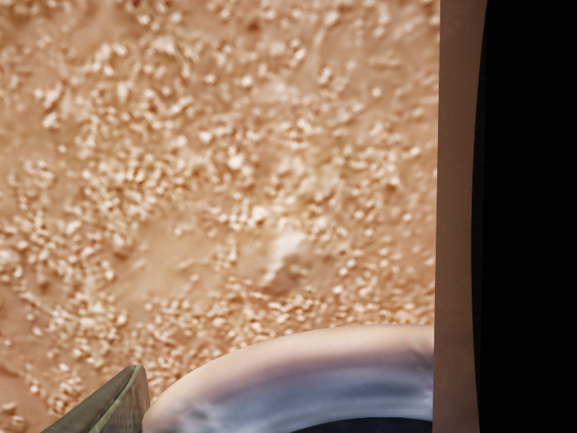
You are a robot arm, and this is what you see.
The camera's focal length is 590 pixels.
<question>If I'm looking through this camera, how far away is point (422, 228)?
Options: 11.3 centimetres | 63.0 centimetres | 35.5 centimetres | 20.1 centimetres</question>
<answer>20.1 centimetres</answer>
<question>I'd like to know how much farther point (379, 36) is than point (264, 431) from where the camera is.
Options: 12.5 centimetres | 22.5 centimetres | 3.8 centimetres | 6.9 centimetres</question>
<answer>6.9 centimetres</answer>
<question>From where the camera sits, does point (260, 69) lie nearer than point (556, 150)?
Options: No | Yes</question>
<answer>No</answer>
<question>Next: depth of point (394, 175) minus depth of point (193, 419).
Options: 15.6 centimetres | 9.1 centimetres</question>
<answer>9.1 centimetres</answer>
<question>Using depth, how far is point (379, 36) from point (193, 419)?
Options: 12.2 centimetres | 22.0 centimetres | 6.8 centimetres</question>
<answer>12.2 centimetres</answer>
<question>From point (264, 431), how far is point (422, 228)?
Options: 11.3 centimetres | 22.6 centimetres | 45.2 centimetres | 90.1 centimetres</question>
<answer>11.3 centimetres</answer>
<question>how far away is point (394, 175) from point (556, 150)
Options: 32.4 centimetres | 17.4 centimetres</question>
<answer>17.4 centimetres</answer>
